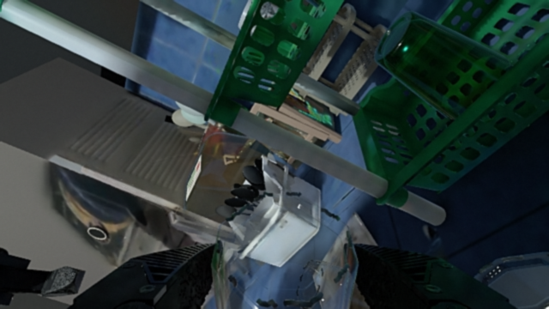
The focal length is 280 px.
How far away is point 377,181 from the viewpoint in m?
0.290

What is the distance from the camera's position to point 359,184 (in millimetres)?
287

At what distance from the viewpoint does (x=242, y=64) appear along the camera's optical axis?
23.5cm

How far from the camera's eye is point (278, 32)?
21.9 centimetres

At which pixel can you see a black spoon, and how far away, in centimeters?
[238,190], 60.7 centimeters

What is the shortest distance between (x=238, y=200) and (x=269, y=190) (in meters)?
0.079

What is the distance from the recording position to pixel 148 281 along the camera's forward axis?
0.312 feet

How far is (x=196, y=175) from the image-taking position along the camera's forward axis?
0.591 m

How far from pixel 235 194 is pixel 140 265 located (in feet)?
1.660

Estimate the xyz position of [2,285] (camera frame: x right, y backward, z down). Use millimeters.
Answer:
(-331, -339, 159)

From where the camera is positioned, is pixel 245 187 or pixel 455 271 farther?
pixel 245 187

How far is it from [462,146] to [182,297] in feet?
0.883

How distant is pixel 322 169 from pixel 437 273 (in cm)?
18.3

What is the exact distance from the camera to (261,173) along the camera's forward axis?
0.590 meters

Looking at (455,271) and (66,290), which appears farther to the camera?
(66,290)

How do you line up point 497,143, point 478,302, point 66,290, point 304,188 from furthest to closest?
1. point 304,188
2. point 66,290
3. point 497,143
4. point 478,302

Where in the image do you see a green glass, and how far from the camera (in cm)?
(435,63), 27.9 cm

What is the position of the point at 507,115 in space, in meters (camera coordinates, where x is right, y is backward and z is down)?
(0.200, -0.240, -0.034)

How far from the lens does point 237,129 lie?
10.40 inches
